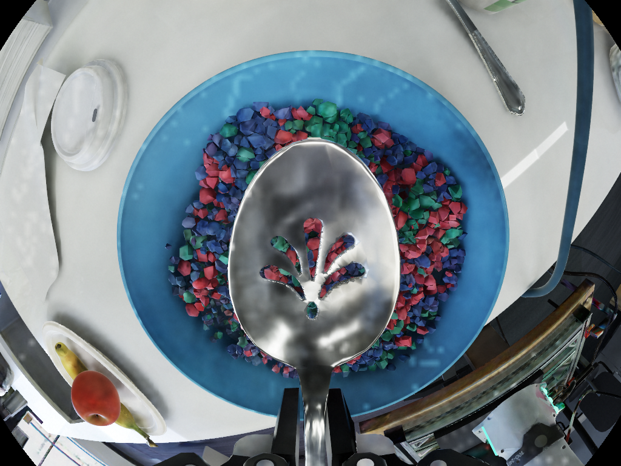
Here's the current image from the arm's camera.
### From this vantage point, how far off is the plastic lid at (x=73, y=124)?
4.5 inches

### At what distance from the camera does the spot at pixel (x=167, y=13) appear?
4.1 inches

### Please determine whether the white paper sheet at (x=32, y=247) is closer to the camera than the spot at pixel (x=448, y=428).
yes

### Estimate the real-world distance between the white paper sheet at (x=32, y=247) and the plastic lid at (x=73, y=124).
7.2 inches

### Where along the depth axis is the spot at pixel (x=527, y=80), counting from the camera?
4.5 inches

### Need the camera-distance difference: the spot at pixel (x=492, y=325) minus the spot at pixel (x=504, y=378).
36.5 inches

